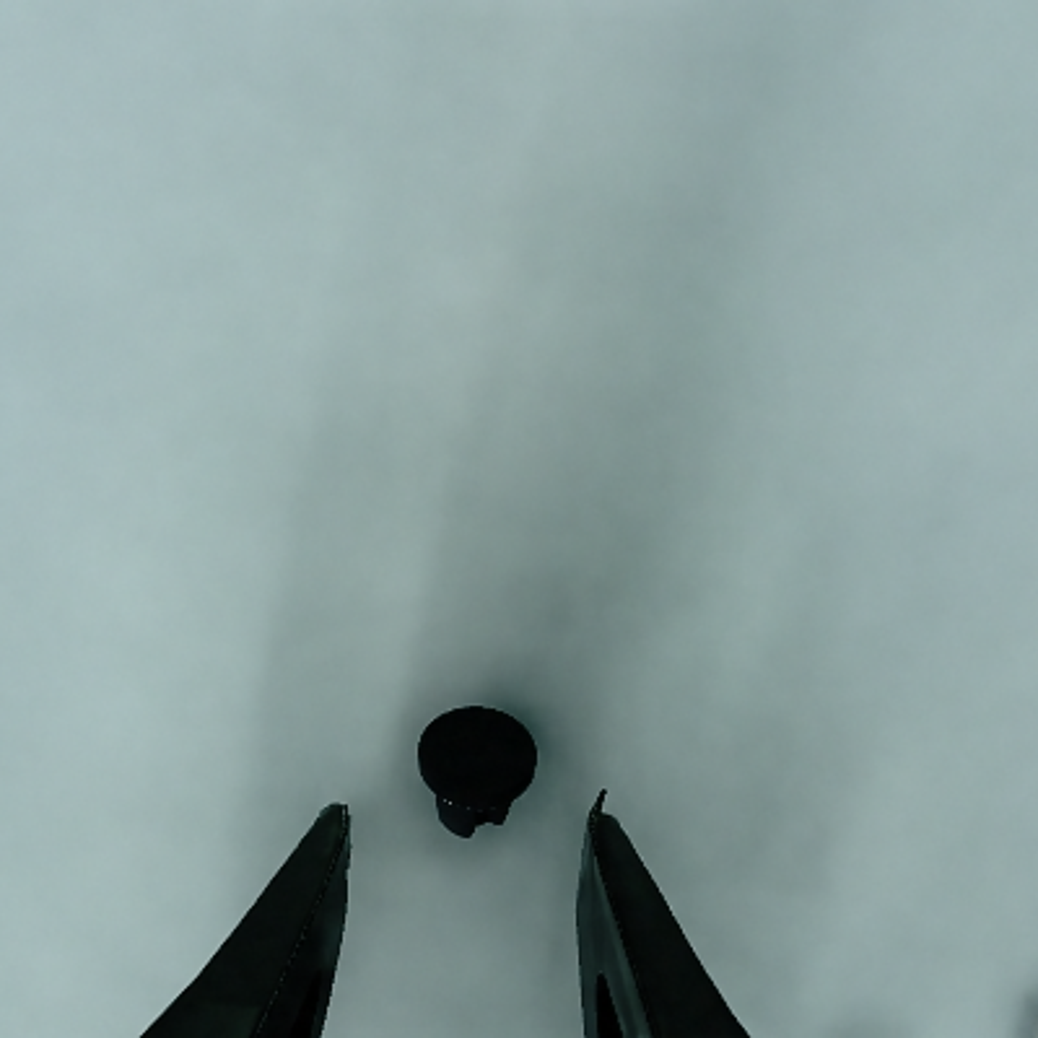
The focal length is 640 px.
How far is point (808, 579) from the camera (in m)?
0.110
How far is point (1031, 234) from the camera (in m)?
0.104
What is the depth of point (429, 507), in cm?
10.9
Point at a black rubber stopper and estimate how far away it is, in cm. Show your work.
Pixel: (481, 777)
Endpoints: (456, 708), (503, 821)
Span in pixels = √((503 - 456)² + (821 - 708)²) = 122 px
Physical span ≈ 1.9 cm
Distance from the camera = focal length · physical span / span in pixels = 640 · 1.9 / 122 = 10.0 cm
